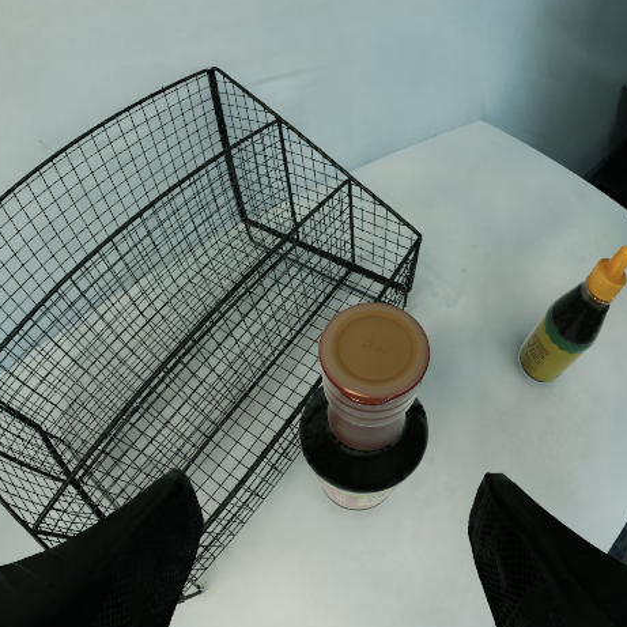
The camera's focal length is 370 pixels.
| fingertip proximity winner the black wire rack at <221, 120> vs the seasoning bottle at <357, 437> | the seasoning bottle |
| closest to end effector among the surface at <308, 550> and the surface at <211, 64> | the surface at <308, 550> |
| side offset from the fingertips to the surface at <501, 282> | 19.4 centimeters to the right |
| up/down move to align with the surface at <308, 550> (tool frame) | 19.6 centimeters down |
